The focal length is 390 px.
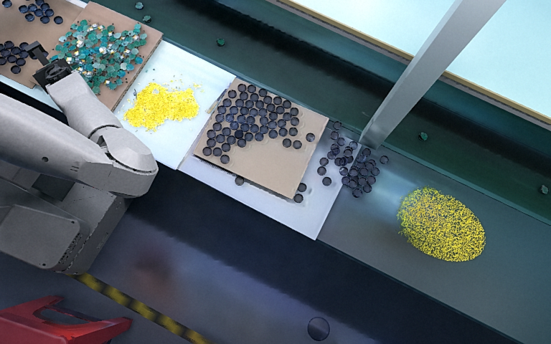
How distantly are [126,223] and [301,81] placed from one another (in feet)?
3.659

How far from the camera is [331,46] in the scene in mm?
1433

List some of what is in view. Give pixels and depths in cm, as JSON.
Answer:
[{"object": "cardboard sheet", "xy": [92, 10], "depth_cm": 137.0}, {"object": "white board", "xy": [175, 148], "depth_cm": 126.6}]

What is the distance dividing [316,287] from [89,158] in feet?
4.483

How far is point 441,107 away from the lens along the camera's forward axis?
1.386 meters

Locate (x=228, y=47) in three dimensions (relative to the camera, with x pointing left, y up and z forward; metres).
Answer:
(0.170, 0.450, 1.403)

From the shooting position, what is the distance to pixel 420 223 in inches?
49.26

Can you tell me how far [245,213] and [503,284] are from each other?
3.717 feet

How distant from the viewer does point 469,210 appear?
1275 mm

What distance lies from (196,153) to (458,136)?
35.53 inches

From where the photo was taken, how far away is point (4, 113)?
0.685 m

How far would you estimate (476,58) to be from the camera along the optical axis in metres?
0.922

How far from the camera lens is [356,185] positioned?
127.5 centimetres

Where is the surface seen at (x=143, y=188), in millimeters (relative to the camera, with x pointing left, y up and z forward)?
(280, -34, 823)

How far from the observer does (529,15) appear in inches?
38.22

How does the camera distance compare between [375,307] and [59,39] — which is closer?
[59,39]

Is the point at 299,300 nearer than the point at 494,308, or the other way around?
the point at 494,308

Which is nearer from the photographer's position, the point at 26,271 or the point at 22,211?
the point at 22,211
